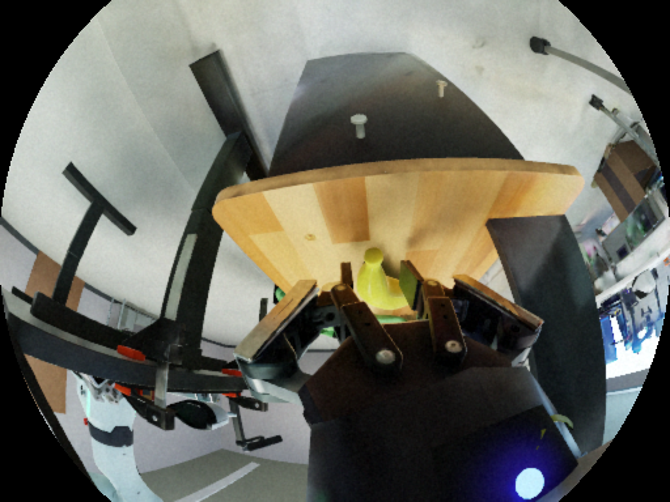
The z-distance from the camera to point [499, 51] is 36 cm.
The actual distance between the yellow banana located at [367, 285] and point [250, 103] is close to 66 cm.
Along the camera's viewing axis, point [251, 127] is 63 cm out.
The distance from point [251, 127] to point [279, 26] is 33 cm.
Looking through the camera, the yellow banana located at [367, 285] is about 19 cm away.
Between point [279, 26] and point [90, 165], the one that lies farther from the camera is point [90, 165].
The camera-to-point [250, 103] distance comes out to 56 cm.
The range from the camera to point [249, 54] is 43 cm.
